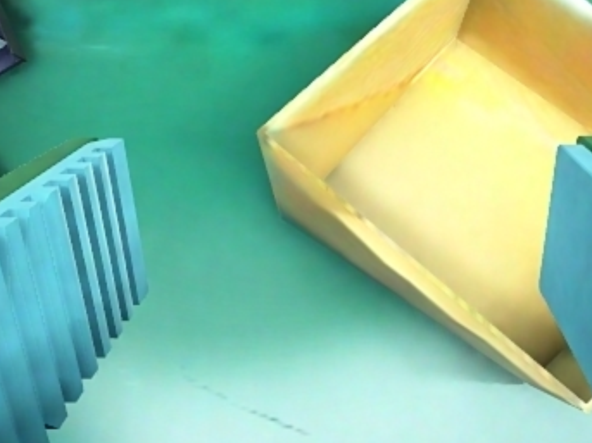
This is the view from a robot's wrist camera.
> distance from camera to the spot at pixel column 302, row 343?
Depth: 346 millimetres.
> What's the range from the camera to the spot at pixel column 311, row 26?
It's about 362 millimetres away.
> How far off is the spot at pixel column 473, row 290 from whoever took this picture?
The depth is 333 millimetres.
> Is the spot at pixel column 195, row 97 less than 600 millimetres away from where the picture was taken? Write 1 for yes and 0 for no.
1
